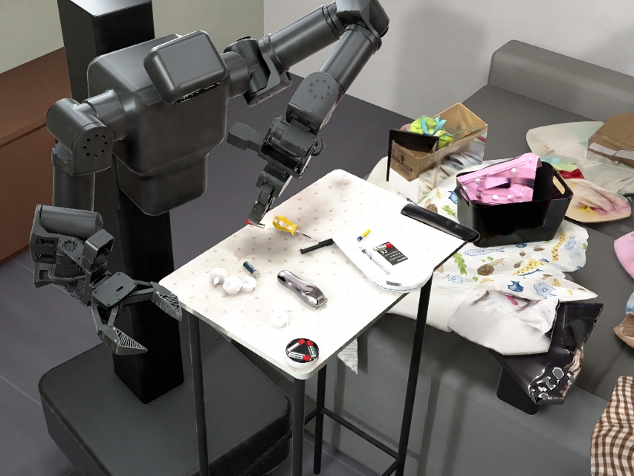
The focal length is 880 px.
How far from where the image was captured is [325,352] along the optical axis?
5.752 feet

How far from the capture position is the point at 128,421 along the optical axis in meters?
2.60

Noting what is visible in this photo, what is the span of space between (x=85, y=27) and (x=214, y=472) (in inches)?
51.48

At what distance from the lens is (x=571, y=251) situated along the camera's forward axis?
101.59 inches

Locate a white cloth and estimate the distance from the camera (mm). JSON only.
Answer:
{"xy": [525, 316], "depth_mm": 2277}

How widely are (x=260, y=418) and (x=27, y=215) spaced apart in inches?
59.84

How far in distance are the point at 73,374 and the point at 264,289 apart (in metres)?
1.11

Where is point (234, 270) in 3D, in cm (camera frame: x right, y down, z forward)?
(-18.2, 7.1, 193.6)

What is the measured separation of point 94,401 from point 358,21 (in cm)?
146.7

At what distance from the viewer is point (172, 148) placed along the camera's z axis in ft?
6.28

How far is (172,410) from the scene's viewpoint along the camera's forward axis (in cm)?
264.2

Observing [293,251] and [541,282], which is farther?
[541,282]

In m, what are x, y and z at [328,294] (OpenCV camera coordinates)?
(0.024, 0.120, 1.887)

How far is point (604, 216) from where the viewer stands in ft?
10.26

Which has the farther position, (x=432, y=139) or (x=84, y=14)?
(x=432, y=139)

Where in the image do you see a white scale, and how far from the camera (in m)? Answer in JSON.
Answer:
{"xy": [406, 273], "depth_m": 1.899}

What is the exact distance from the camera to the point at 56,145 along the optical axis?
5.994 feet

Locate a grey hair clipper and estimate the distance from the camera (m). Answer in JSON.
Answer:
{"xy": [297, 284], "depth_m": 1.864}

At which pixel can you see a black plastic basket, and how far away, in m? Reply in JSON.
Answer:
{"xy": [548, 204], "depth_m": 2.530}

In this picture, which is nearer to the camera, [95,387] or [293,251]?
[293,251]

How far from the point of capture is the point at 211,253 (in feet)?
6.49
